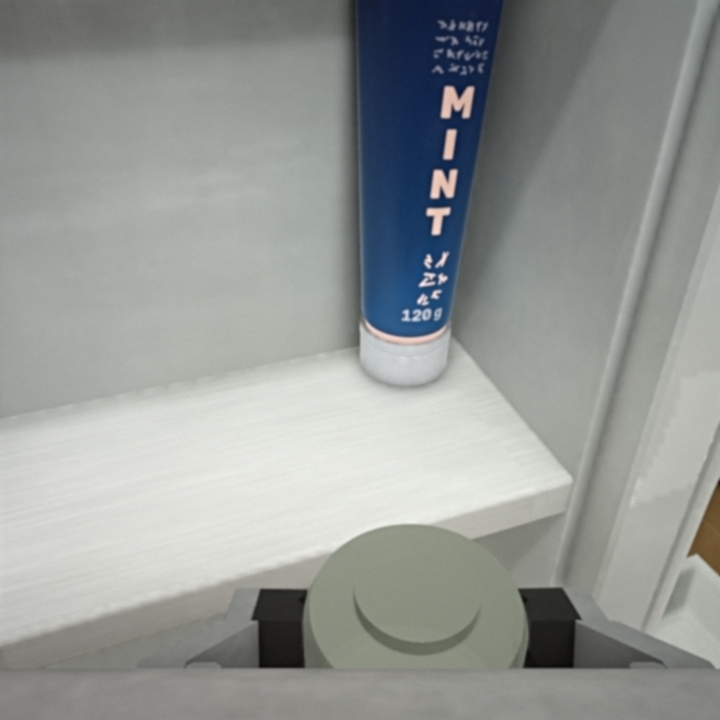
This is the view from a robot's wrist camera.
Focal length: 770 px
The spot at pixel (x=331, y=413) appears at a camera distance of 10.8 inches.
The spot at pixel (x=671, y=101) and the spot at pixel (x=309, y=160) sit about 4.7 inches from each other.
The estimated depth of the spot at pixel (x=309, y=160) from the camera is 10.1 inches.
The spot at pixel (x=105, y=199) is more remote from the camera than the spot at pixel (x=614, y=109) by 1.7 inches.
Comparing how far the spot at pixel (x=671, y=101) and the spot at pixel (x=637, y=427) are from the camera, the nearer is the spot at pixel (x=671, y=101).
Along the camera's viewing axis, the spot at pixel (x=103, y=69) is 8.6 inches out.
